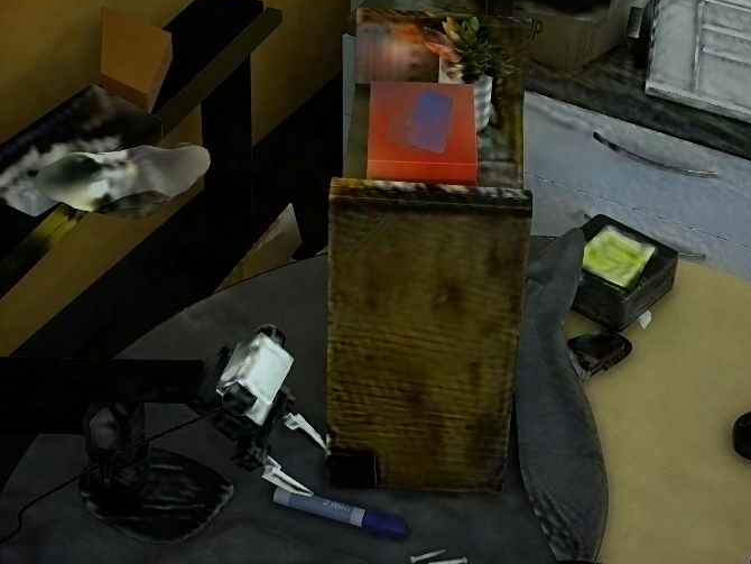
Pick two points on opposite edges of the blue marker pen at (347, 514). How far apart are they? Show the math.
True size ≈ 13.3 cm
Edges: (274, 494), (406, 530)
Apparent size = √((406 − 274)² + (530 − 494)²) = 137 px
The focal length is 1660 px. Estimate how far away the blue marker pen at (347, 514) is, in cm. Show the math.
Depth = focal length × true size / apparent size = 1660 × 13.3 / 137 = 161.2 cm
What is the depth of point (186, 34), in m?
2.570
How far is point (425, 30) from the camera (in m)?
1.616
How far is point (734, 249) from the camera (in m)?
2.531
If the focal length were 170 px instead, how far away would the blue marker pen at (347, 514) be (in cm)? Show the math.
Depth = focal length × true size / apparent size = 170 × 13.3 / 137 = 16.5 cm
